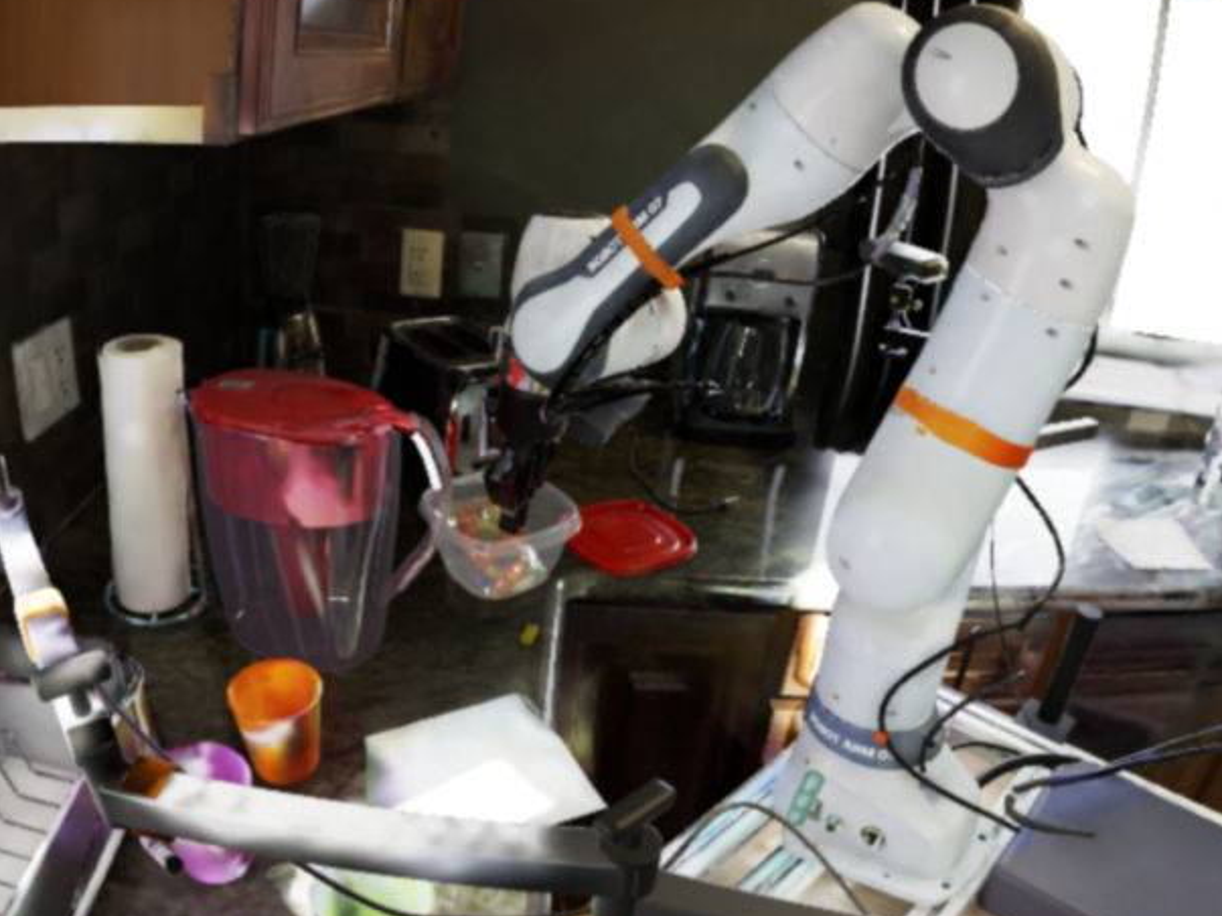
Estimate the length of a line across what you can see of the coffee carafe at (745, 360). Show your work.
Real size ≈ 16.1 cm
Edges: (738, 415), (752, 314)
Apparent size = sqrt((752 - 738)^2 + (415 - 314)^2) = 102 px
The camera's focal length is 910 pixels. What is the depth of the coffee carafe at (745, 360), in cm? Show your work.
Depth = focal length * real size / apparent size = 910 * 16.1 / 102 = 143.6 cm
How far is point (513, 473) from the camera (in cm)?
90.2
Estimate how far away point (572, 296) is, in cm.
72.1
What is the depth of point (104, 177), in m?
0.977
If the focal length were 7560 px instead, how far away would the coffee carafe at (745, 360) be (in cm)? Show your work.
Depth = focal length * real size / apparent size = 7560 * 16.1 / 102 = 1193.3 cm
